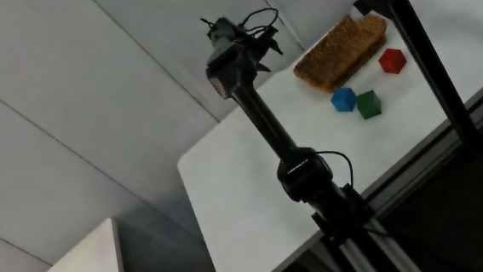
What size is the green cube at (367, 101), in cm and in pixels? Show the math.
Physical span ≈ 6.8 cm
Edges: (364, 93), (373, 116)
Span in pixels = √((373 - 364)² + (116 - 93)²) = 25 px
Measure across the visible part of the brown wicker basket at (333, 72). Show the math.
Physical span ≈ 29.6 cm
Edges: (308, 85), (379, 17)
Span in pixels = √((379 - 308)² + (85 - 17)²) = 98 px
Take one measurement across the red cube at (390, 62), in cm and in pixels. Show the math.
Physical span ≈ 7.6 cm
Edges: (385, 71), (400, 50)
Span in pixels = √((400 - 385)² + (71 - 50)²) = 26 px
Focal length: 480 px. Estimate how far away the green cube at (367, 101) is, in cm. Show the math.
Depth = focal length · physical span / span in pixels = 480 · 6.8 / 25 = 130.6 cm
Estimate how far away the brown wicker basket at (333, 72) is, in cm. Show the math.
Depth = focal length · physical span / span in pixels = 480 · 29.6 / 98 = 145.0 cm
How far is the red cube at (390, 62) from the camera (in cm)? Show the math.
Depth = focal length · physical span / span in pixels = 480 · 7.6 / 26 = 140.3 cm
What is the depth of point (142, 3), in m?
1.449
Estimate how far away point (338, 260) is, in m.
1.982
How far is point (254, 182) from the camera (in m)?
1.410
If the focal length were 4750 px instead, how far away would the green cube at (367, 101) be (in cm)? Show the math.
Depth = focal length · physical span / span in pixels = 4750 · 6.8 / 25 = 1292.0 cm
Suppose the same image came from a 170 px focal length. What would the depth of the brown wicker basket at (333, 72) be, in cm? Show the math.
Depth = focal length · physical span / span in pixels = 170 · 29.6 / 98 = 51.3 cm
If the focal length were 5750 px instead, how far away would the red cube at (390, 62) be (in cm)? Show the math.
Depth = focal length · physical span / span in pixels = 5750 · 7.6 / 26 = 1680.8 cm
